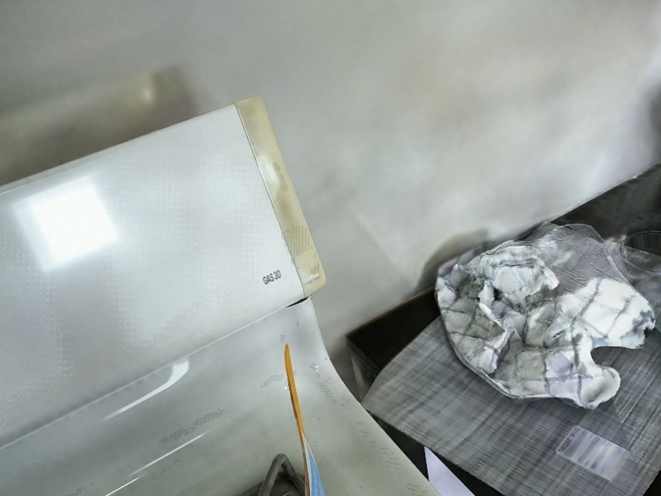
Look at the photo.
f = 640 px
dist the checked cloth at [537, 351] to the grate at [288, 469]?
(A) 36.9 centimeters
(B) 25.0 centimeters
A
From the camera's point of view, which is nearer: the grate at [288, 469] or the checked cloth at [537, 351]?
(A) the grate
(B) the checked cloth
A
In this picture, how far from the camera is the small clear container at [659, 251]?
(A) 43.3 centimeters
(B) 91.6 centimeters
B
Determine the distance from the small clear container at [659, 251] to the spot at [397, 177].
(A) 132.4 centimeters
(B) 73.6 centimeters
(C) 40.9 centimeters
C
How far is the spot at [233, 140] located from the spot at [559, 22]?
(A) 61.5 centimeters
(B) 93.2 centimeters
A
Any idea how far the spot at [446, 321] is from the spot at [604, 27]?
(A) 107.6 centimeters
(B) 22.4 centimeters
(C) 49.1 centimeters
C
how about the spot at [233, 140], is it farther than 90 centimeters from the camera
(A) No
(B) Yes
A
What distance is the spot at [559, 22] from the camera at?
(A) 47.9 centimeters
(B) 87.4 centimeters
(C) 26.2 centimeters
B
